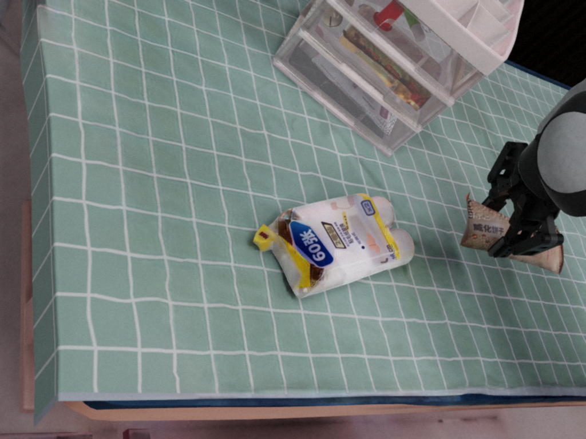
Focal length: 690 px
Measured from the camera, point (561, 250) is 907 mm away.
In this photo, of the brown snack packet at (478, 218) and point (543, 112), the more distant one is point (543, 112).
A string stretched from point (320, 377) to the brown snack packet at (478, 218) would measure 271 mm.
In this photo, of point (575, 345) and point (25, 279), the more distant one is point (25, 279).
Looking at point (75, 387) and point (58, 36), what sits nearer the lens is point (75, 387).
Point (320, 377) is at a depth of 718 mm.
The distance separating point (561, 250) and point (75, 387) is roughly 637 mm.
